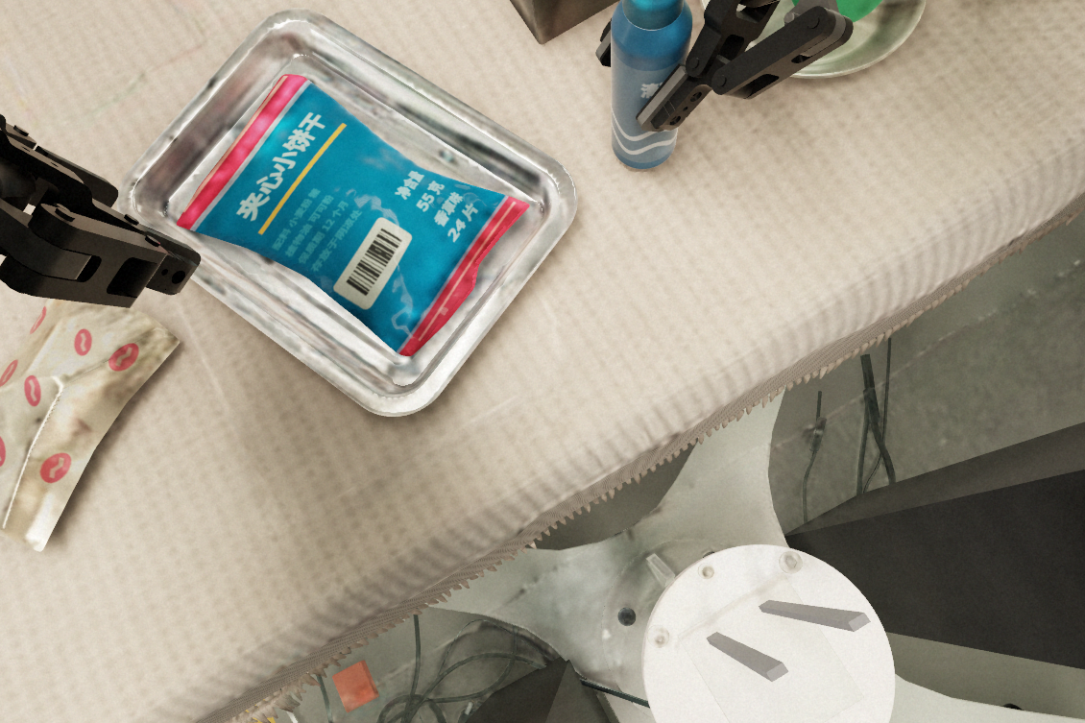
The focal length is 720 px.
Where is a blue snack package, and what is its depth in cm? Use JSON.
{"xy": [373, 260], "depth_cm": 40.8}
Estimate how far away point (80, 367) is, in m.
0.411
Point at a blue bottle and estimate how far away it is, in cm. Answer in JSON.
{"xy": [651, 57], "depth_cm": 34.7}
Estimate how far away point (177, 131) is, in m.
0.456
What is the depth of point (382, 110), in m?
0.467
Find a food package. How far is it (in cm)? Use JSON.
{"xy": [74, 373], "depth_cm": 40.8}
